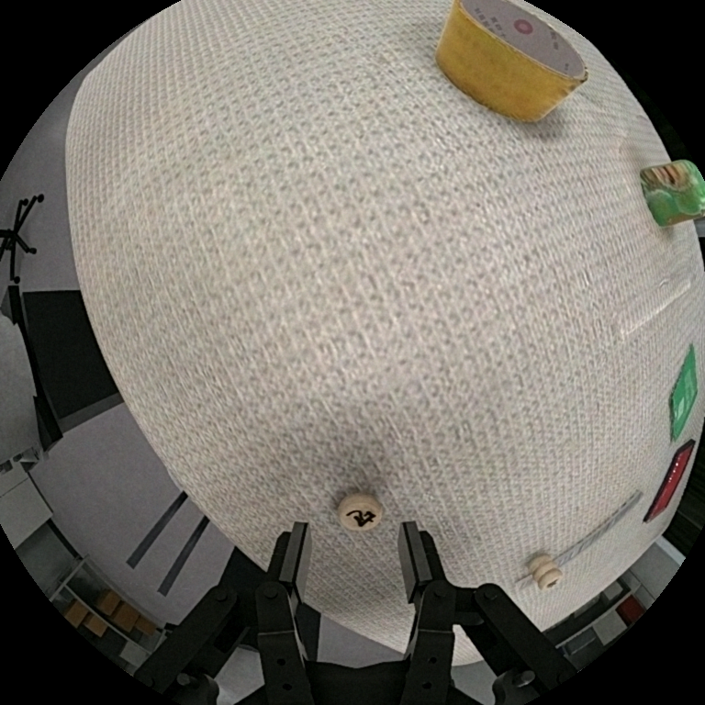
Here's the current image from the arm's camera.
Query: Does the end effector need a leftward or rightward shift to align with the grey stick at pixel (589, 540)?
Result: Right, no doubt.
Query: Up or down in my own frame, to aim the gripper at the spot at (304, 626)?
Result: For pointing at the spot at (304, 626), the required vertical shift in the gripper's frame is down.
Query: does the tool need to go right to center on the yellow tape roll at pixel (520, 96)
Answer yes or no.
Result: yes
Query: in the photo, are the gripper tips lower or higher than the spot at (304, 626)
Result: In the photo, the gripper tips appear higher than the spot at (304, 626).
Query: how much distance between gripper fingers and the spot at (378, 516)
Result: It's 3 centimetres.
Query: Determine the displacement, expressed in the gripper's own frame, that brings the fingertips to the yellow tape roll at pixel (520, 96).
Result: Go 9 centimetres to the right, 23 centimetres up and 2 centimetres forward.
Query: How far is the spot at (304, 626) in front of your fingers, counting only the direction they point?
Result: The spot at (304, 626): 9 centimetres.
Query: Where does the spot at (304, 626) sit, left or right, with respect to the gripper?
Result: Hmm, left.
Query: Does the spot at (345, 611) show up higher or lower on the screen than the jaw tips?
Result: The spot at (345, 611) is lower in the picture.
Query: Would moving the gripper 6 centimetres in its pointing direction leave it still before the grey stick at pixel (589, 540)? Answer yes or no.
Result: no
